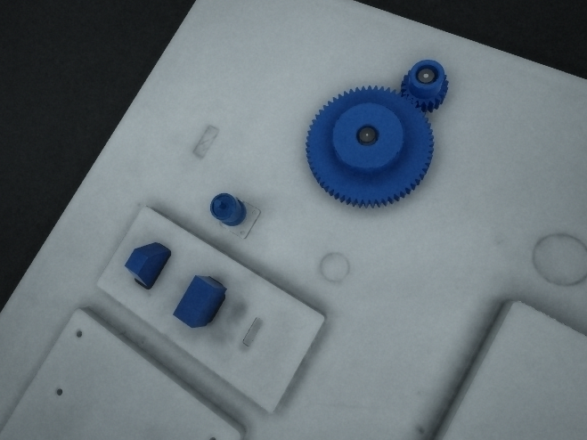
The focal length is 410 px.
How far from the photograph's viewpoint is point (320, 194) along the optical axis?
0.698ft

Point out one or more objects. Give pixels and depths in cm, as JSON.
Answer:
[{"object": "small blue block", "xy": [150, 254], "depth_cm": 20.1}, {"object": "large blue gear", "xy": [339, 167], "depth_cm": 20.3}, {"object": "blue stepped cylinder", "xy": [223, 208], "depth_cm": 19.1}, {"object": "blue angular block", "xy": [200, 293], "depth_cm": 18.9}, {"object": "small blue gear", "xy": [436, 96], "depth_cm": 20.0}]

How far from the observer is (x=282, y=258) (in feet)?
0.69

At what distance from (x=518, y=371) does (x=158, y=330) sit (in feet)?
0.54

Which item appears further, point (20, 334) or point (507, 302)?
point (20, 334)

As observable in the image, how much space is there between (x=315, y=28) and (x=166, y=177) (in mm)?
122

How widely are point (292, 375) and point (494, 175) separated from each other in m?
0.13

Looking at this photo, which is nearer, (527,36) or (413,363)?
(413,363)

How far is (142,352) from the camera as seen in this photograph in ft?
0.69

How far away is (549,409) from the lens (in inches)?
6.49

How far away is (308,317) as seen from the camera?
19.4 centimetres

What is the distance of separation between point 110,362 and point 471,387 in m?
0.17

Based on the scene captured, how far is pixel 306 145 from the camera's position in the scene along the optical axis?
0.21 metres

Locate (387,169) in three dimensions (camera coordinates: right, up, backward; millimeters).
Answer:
(46, 25, -198)

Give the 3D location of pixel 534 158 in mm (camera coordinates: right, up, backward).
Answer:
(114, 29, -196)

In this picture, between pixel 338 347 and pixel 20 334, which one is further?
pixel 20 334

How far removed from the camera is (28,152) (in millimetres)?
264

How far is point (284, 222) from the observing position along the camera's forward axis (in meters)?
0.21
